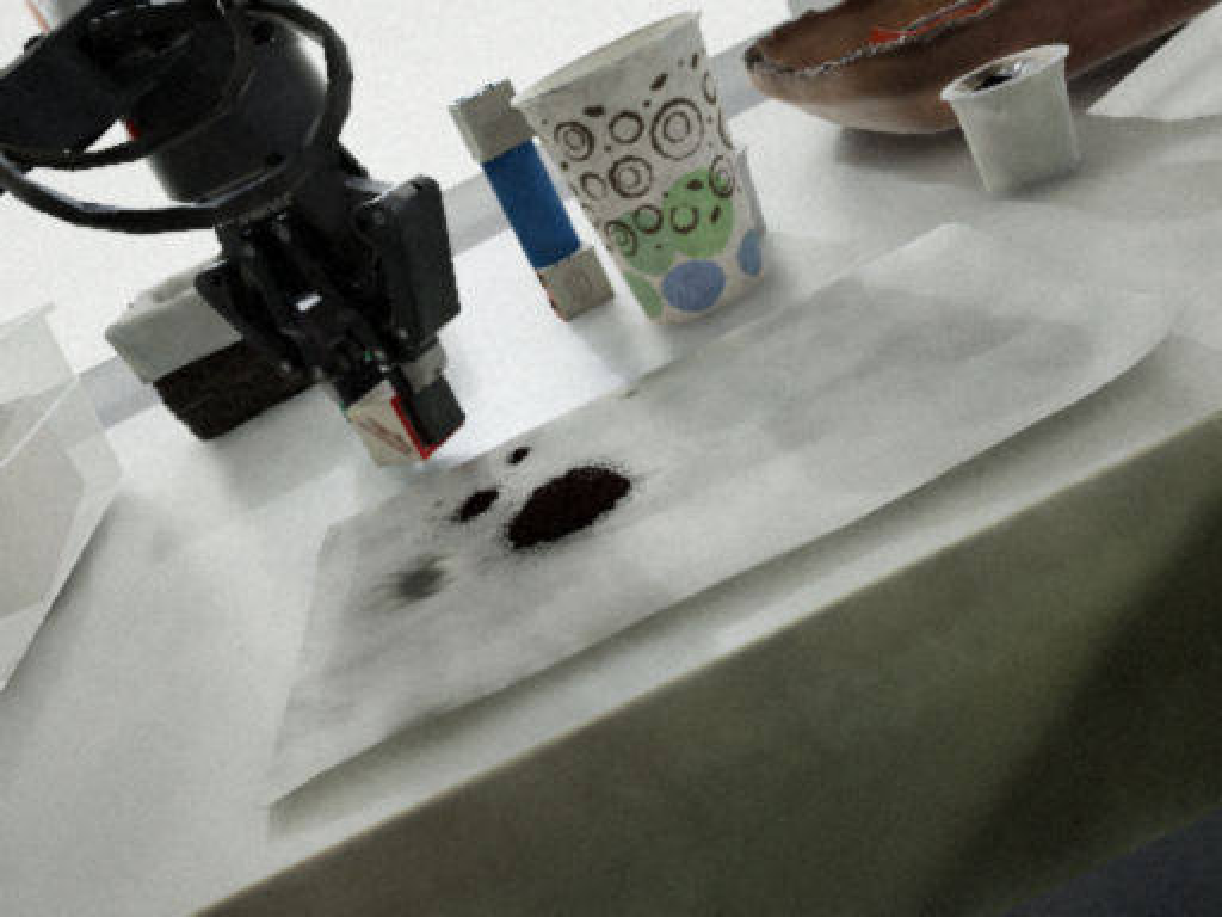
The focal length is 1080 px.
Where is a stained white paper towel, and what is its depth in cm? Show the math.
Pixel: (418, 610)
Edges: (293, 669), (1088, 279)
Size in pixels = √((1088 - 293)² + (669 - 279)²) = 886 px
Real size ≈ 27.7 cm
Distance from the camera = focal length · real size / size in pixels = 1080 · 27.7 / 886 = 33.8 cm
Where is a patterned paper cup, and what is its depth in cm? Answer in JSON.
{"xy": [645, 180], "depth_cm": 44.4}
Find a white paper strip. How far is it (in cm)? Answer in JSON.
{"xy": [1196, 91], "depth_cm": 34.4}
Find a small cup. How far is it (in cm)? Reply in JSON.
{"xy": [1032, 132], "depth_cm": 42.3}
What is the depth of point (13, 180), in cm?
24.5
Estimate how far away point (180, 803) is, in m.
0.310
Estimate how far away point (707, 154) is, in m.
0.448
